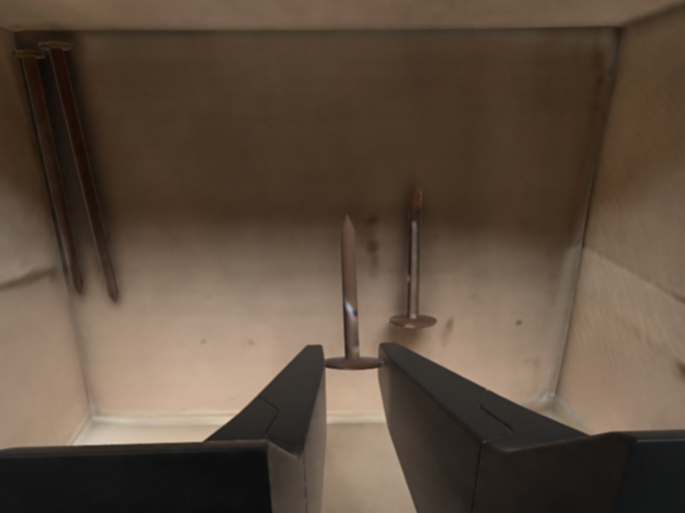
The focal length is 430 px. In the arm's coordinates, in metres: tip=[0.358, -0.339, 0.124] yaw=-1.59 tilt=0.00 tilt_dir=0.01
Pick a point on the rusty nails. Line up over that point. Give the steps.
Rusty nails: at (88, 186)
Spot straight below the gripper: (333, 307)
Error right in the image: about -0.074 m
Error up in the image: about 0.044 m
Image right, in the arm's axes = (cos(yaw), sin(yaw)) = (cos(-1.59), sin(-1.59)) = (-0.019, -1.000)
Image up, in the arm's axes = (-sin(yaw), cos(yaw)) = (1.000, -0.019)
Move = error right * image right + error up * image up = -0.074 * (-0.019, -1.000) + 0.044 * (1.000, -0.019) = (0.045, 0.073) m
New position = tip + move = (0.358, -0.339) + (0.045, 0.073) = (0.403, -0.266) m
Distance to move = sqrt(0.045^2 + 0.073^2) = 0.086 m
Lined up before moving (within 0.02 m)? 0.086 >= 0.02, so no
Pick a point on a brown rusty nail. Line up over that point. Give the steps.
Brown rusty nail: at (412, 285)
Spot straight below the gripper: (333, 307)
Error right in the image: about 0.025 m
Error up in the image: about 0.008 m
Image right, in the arm's axes = (cos(yaw), sin(yaw)) = (cos(-1.59), sin(-1.59)) = (-0.019, -1.000)
Image up, in the arm's axes = (-sin(yaw), cos(yaw)) = (1.000, -0.019)
Move = error right * image right + error up * image up = 0.025 * (-0.019, -1.000) + 0.008 * (1.000, -0.019) = (0.008, -0.025) m
New position = tip + move = (0.358, -0.339) + (0.008, -0.025) = (0.366, -0.364) m
Distance to move = sqrt(0.008^2 + (-0.025)^2) = 0.026 m
Lined up before moving (within 0.02 m)? 0.026 >= 0.02, so no
